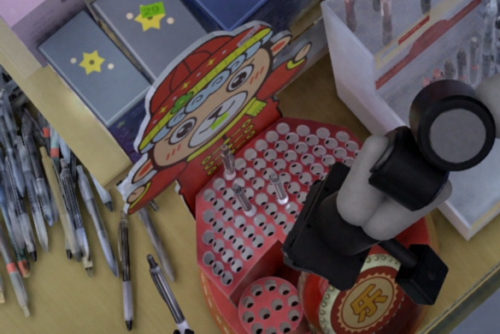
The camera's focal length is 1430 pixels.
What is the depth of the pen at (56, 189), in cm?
170.2
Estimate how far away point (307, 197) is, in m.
1.295
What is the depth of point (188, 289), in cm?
166.2
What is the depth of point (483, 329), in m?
2.393
